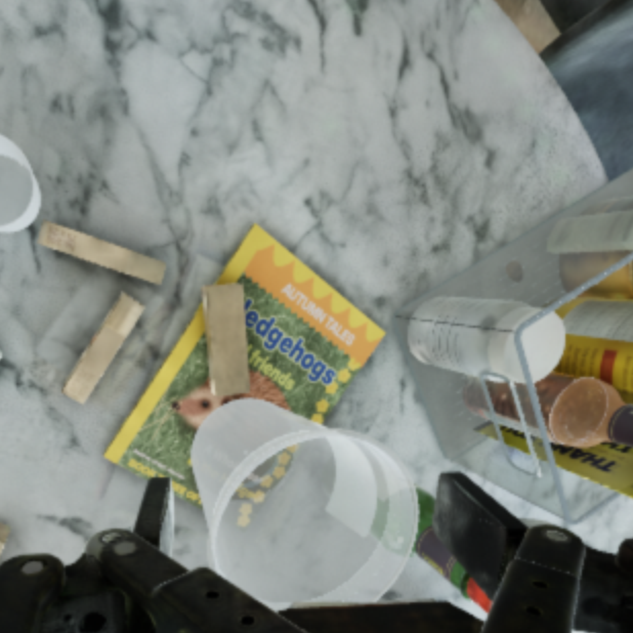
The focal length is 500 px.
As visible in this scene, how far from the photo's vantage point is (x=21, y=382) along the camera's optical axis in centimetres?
30.3

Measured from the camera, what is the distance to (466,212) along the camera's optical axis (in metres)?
0.436

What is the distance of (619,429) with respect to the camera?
1.107 feet

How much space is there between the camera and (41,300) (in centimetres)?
30.8

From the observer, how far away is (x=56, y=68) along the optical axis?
1.015ft

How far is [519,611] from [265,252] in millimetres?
301

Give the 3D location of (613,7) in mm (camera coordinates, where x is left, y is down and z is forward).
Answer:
(-286, -292, 661)

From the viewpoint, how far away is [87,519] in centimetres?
32.3

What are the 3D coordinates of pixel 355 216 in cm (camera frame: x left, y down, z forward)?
(-2.1, -6.3, 39.7)

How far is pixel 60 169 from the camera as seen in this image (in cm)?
31.1

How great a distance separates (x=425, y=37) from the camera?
0.409 meters

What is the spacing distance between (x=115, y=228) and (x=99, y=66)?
90mm

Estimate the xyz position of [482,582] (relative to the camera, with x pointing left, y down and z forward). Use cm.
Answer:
(-4.4, 7.4, 13.1)

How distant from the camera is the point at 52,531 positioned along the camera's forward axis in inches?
12.31
